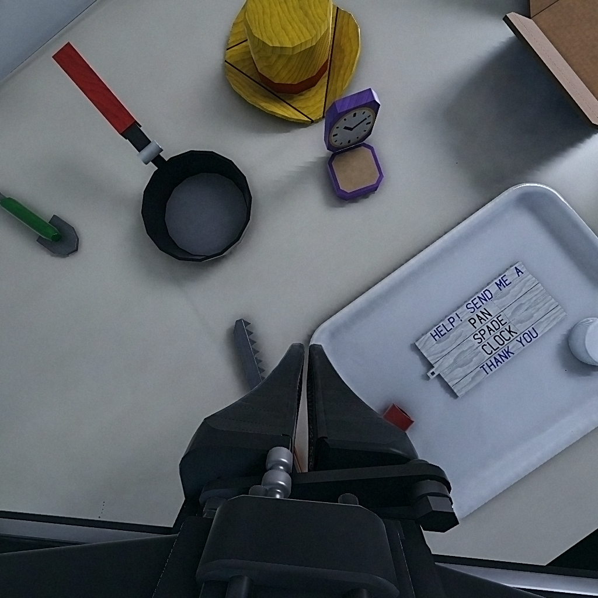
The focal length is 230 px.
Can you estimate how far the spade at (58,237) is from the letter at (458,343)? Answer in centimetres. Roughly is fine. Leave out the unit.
40
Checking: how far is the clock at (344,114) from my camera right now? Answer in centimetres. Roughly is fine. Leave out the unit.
18
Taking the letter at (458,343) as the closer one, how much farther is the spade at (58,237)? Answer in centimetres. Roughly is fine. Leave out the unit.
3
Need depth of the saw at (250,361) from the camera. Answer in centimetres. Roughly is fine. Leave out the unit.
21
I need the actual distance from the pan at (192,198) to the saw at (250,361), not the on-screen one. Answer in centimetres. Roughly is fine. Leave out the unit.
17
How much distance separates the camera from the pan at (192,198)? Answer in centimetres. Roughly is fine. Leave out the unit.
23
